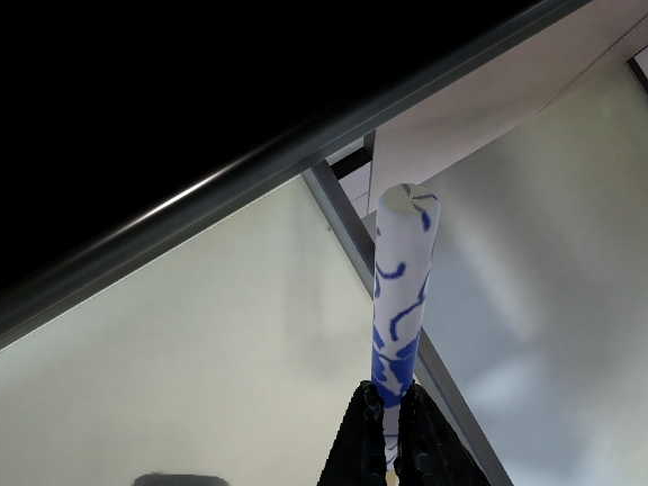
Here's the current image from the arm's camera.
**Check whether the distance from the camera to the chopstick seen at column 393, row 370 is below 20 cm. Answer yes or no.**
Yes

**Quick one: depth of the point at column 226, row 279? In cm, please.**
I'd say 41.5 cm.

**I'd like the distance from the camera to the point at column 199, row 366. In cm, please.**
The camera is 41.1 cm from the point at column 199, row 366.

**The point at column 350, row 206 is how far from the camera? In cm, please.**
Roughly 32.9 cm.

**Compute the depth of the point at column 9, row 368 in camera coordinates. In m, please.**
The camera is 0.426 m from the point at column 9, row 368.

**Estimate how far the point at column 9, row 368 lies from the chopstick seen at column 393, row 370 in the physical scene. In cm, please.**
They're about 47.6 cm apart.

